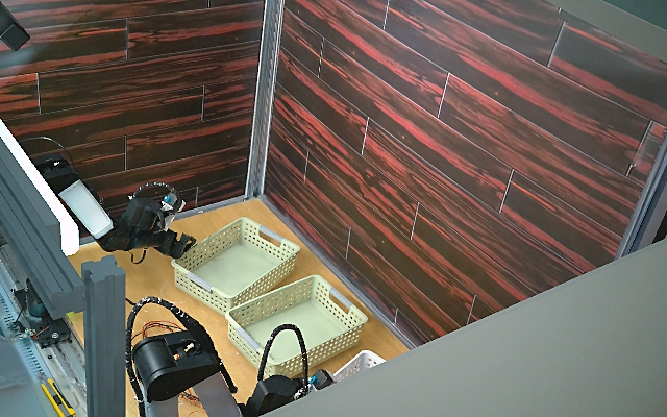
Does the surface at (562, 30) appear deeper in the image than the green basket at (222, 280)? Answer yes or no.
No.
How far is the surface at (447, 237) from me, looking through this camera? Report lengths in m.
1.88
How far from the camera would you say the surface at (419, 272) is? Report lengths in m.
2.01
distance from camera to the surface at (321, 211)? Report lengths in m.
2.31
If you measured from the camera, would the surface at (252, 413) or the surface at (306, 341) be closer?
surface at (252, 413)
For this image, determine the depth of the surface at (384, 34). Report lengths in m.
1.89
